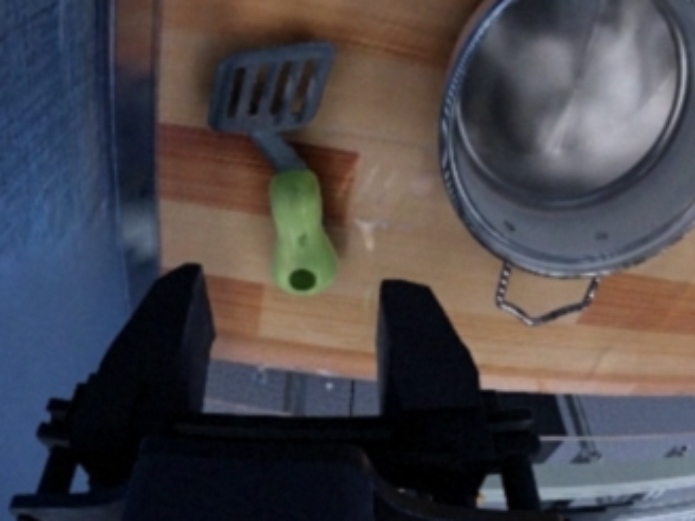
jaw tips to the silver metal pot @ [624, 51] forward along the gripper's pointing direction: 1.8 in
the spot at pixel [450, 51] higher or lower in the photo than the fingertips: higher
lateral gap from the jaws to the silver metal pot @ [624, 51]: right: 3.9 in
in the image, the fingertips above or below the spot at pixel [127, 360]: above
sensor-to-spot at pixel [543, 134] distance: 6.0 in
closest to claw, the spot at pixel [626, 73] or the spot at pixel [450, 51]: the spot at pixel [450, 51]
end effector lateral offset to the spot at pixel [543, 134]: right: 3.0 in
